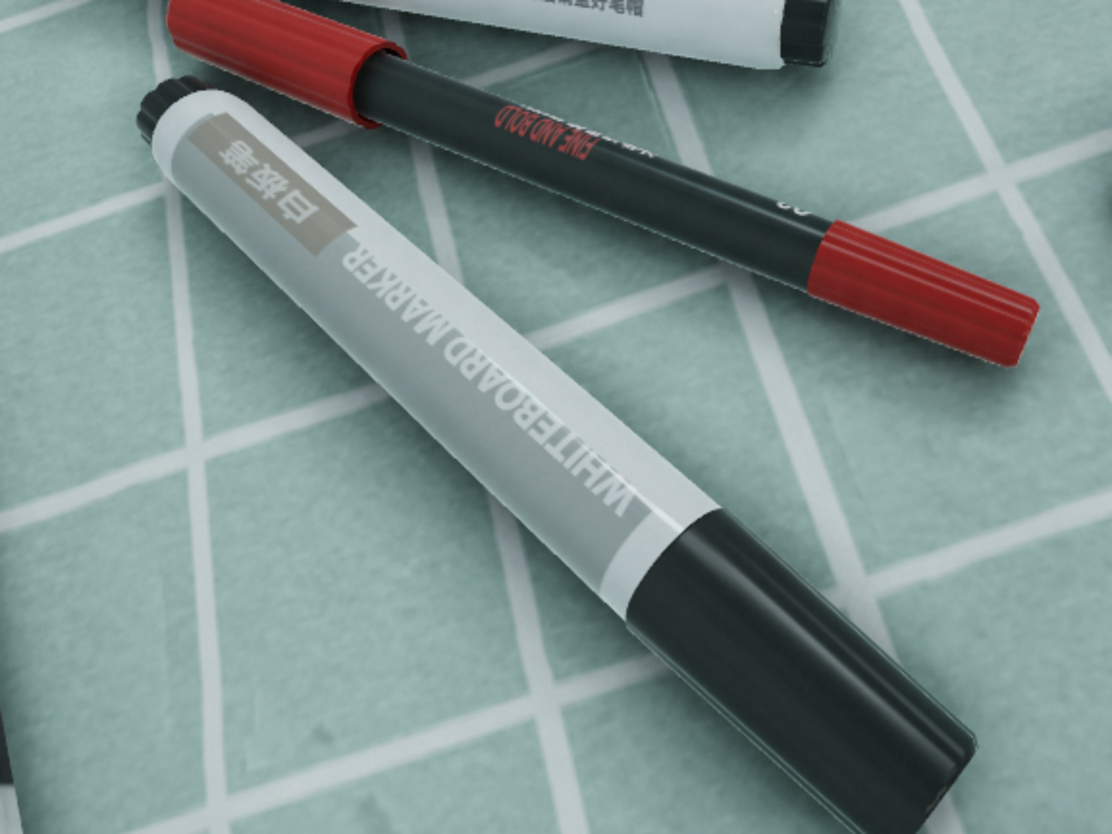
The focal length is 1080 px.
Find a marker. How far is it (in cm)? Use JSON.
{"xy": [461, 364], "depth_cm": 13.0}
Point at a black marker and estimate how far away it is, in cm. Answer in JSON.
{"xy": [488, 137], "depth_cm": 15.2}
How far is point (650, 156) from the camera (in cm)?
14.7
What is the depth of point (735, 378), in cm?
14.2
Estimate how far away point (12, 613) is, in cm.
14.1
